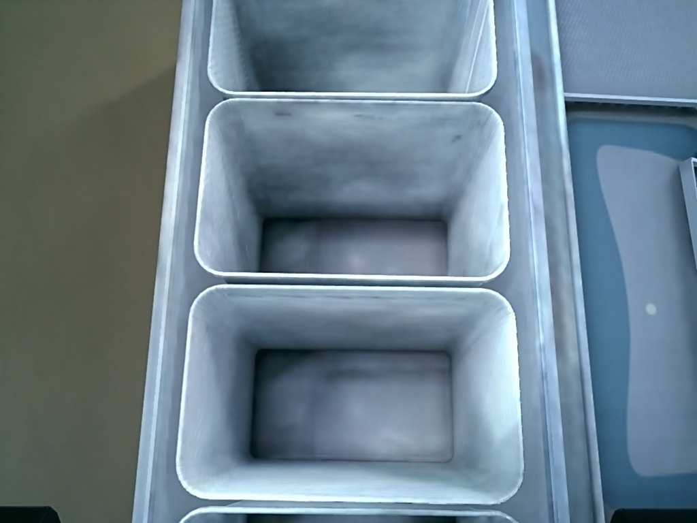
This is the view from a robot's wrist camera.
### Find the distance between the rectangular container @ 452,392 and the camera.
247 mm

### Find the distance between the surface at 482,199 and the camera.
201 mm

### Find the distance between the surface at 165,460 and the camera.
158 mm

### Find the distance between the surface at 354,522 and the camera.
237 mm

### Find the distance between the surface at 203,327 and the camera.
177 mm

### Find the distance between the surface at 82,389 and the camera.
257 mm

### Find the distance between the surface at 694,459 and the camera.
176 mm

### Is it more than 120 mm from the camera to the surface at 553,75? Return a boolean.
true

